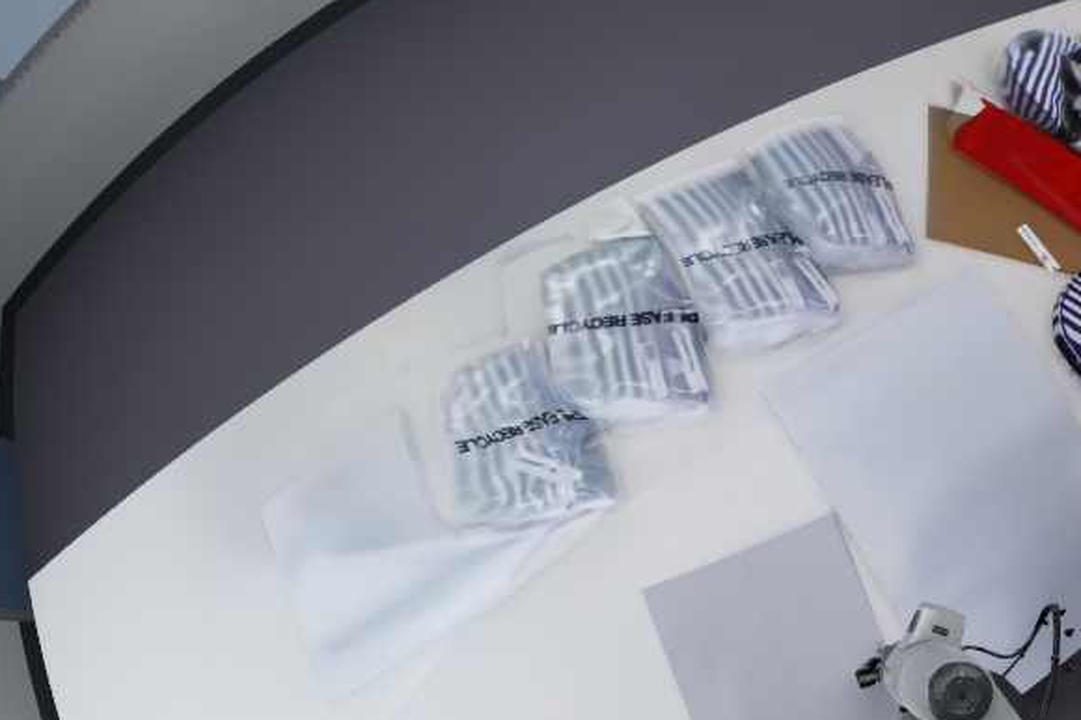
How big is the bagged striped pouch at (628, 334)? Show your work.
Real span ≈ 32.8 cm
Opposite edges: (616, 244), (641, 430)
Apparent span = √((641 - 616)² + (430 - 244)²) = 188 px
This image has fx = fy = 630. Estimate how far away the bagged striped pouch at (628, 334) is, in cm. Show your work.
Depth = focal length · real span / apparent span = 630 · 32.8 / 188 = 109.9 cm
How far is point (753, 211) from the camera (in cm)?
106.3
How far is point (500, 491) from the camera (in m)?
0.98
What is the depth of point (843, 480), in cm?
98.4
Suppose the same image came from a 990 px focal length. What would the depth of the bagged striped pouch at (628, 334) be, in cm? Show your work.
Depth = focal length · real span / apparent span = 990 · 32.8 / 188 = 172.7 cm
